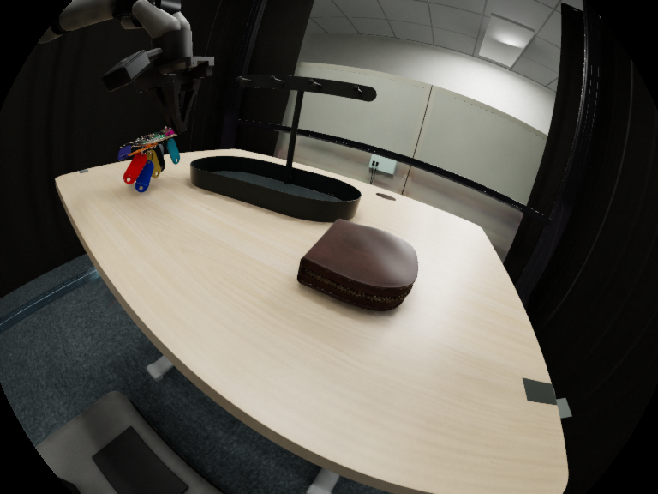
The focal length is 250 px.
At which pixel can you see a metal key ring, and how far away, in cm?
(146,167), 27.0 cm

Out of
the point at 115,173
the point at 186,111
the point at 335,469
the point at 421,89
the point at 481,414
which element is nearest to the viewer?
the point at 335,469

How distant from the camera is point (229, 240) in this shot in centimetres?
21.8

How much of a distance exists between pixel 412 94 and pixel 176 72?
1622 millimetres

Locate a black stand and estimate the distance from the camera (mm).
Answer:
[287, 183], 432 mm

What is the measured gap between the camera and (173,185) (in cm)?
32.2

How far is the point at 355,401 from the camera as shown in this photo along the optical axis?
10.5 centimetres

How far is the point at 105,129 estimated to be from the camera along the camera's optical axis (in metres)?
0.89

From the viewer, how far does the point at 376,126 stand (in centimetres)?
150.3

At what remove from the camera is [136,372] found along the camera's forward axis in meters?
0.61

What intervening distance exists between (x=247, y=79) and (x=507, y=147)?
1653 millimetres

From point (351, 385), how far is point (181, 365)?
0.09m

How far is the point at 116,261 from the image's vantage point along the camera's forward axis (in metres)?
0.15

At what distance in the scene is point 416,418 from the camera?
10.0 centimetres

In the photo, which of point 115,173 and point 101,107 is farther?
point 101,107

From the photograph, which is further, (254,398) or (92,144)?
(92,144)

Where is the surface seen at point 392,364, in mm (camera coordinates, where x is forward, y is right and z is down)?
(132, 38, 70)

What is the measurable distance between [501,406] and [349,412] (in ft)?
0.34

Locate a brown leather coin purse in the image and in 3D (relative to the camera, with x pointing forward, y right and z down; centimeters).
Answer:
(391, 276), at (16.8, 4.4, 2.1)

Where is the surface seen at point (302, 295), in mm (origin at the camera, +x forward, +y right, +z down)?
(173, -19, 35)
